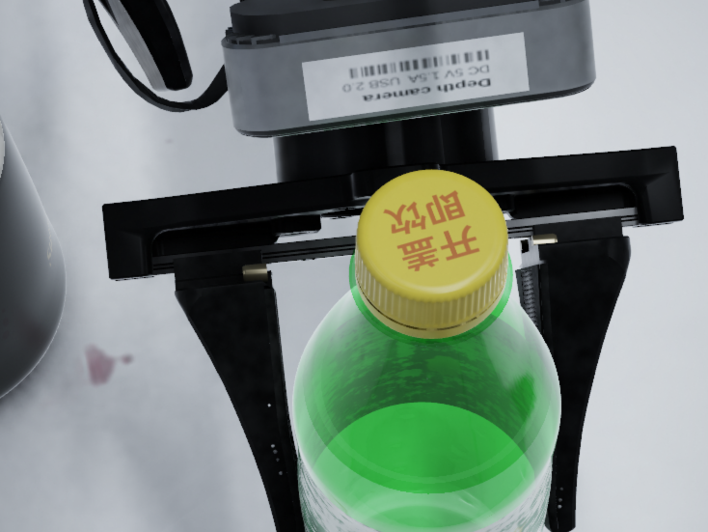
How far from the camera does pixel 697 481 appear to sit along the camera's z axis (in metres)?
0.679

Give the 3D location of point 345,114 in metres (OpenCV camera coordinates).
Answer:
(-0.002, -0.033, 0.464)

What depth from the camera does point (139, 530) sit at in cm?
67.6

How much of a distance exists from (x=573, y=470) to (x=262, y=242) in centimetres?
9.7

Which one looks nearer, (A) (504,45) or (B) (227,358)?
(A) (504,45)

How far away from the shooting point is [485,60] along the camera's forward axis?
0.463 meters

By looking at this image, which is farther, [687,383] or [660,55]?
[660,55]

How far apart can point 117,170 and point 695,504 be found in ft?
0.743

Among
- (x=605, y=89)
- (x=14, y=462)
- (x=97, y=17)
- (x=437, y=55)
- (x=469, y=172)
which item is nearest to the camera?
(x=437, y=55)

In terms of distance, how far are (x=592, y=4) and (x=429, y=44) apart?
31.8cm

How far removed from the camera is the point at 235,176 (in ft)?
2.419

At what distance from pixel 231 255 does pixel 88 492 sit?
17.1 centimetres

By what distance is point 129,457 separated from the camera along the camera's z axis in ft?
2.257

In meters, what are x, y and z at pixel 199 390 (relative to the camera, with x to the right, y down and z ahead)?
(-0.050, 0.040, 0.699)

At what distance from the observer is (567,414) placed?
533 mm

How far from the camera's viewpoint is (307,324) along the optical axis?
2.327ft

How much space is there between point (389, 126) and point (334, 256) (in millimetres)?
41

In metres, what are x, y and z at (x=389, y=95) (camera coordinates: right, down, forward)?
(0.008, -0.037, 0.463)

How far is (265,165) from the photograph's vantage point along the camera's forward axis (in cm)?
73.9

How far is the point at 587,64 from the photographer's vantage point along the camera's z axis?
469 mm

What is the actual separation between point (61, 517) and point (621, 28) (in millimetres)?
262

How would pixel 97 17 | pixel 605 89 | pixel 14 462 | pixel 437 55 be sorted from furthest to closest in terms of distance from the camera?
pixel 605 89 → pixel 14 462 → pixel 97 17 → pixel 437 55

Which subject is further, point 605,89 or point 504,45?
point 605,89
